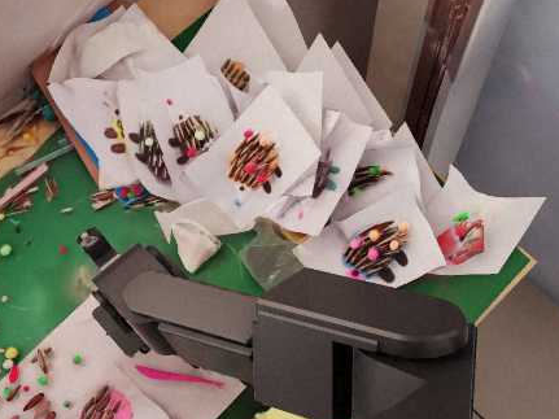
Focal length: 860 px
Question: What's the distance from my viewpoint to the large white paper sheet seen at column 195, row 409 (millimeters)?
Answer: 994

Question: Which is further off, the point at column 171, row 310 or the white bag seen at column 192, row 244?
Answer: white bag seen at column 192, row 244

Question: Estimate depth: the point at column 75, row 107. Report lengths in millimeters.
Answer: 1081

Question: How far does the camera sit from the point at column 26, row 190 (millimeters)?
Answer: 1091

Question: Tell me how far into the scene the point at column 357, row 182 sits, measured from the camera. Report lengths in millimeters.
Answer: 1038

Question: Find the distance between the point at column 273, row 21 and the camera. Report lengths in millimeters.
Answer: 1155

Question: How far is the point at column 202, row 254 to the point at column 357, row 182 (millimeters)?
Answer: 206

